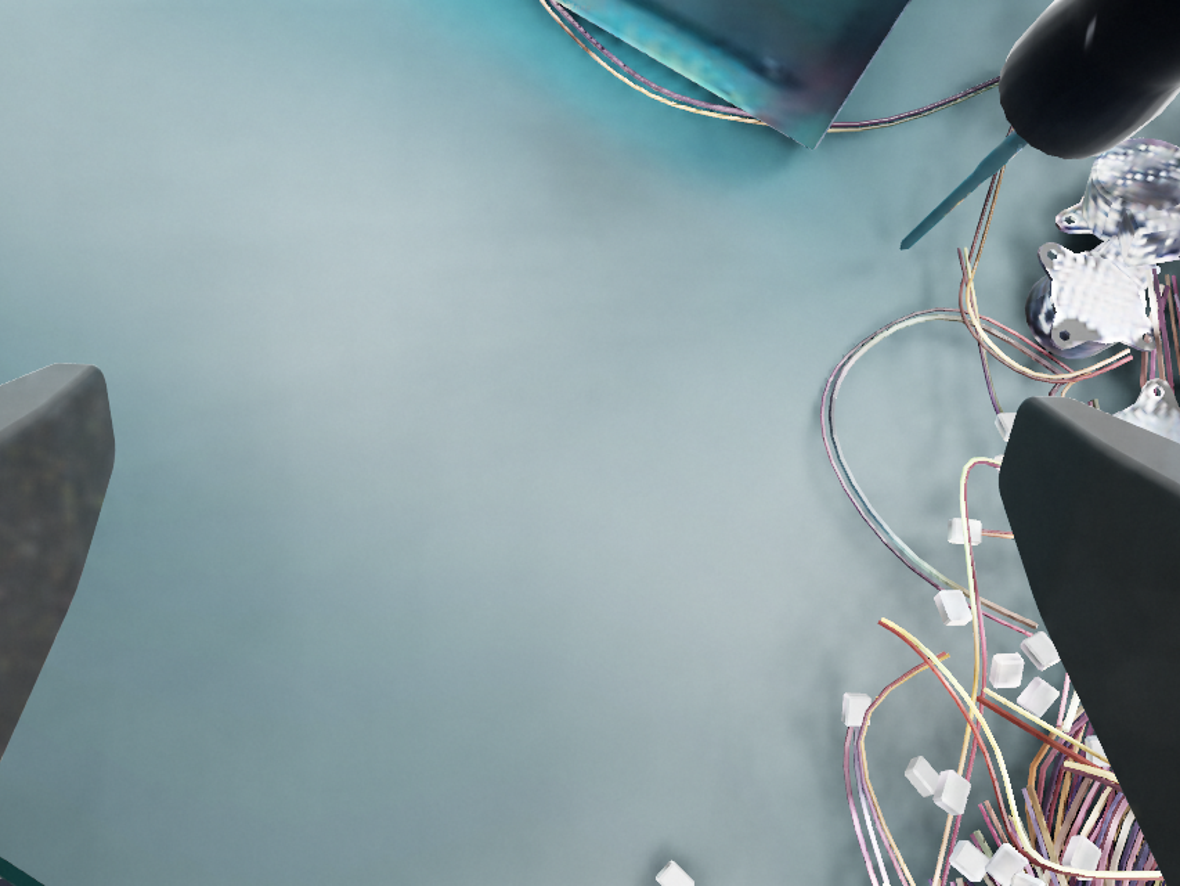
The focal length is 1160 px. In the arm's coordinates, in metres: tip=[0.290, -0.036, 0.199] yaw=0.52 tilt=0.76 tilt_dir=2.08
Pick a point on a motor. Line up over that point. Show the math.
Motor: at (1093, 310)
Going straight down, the gripper lands at: (499, 596)
Gap right in the picture ~ 0.143 m
Gap up in the picture ~ 0.073 m
Picture right, in the arm's axes = (cos(yaw), sin(yaw)) = (cos(0.52), sin(0.52)) = (0.868, 0.497)
Picture up, in the arm's axes = (-sin(yaw), cos(yaw)) = (-0.497, 0.868)
Move = gap right * picture right + gap up * picture up = 0.143 * (0.868, 0.497) + 0.073 * (-0.497, 0.868) = (0.088, 0.134) m
New position = tip + move = (0.290, -0.036) + (0.088, 0.134) = (0.378, 0.098) m
Distance to move = sqrt(0.088**2 + 0.134**2) = 0.160 m
Lined up already (within 0.02 m)? 0.160 >= 0.02, so no
